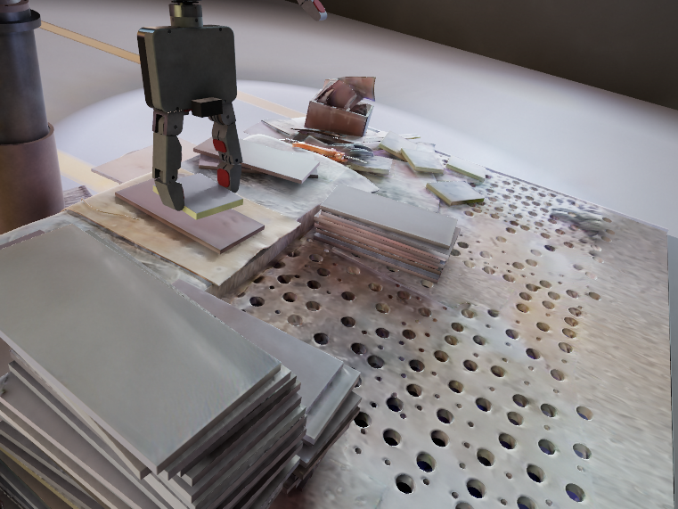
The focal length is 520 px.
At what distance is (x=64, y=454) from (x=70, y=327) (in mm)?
145

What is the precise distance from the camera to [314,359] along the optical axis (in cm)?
66.7

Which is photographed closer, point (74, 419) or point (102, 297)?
point (102, 297)

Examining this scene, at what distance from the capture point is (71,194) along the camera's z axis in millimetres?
1967

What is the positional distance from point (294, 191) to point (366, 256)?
0.233 meters

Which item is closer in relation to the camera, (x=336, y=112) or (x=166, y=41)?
(x=166, y=41)

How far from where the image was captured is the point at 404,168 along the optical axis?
1.477 m

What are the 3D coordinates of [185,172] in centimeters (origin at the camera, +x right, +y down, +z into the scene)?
(-33.5, -17.9, 114.2)

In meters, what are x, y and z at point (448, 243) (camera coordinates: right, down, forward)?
(0.215, -0.021, 1.024)

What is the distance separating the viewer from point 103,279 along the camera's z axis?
46.1cm

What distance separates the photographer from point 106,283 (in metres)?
0.458

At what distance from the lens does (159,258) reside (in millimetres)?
881

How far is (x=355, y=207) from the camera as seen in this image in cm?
108.5

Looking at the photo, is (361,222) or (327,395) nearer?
(327,395)

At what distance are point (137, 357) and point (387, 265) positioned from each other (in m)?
0.713

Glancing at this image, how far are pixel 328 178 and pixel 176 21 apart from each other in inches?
21.89

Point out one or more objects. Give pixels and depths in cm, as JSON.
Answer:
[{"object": "flat tan sheet", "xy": [200, 258], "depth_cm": 89.6}, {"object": "flat rectangular tile", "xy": [292, 169], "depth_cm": 120.5}, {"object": "stacked flat tile", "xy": [218, 470], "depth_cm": 38.2}]

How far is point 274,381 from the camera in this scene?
0.410m
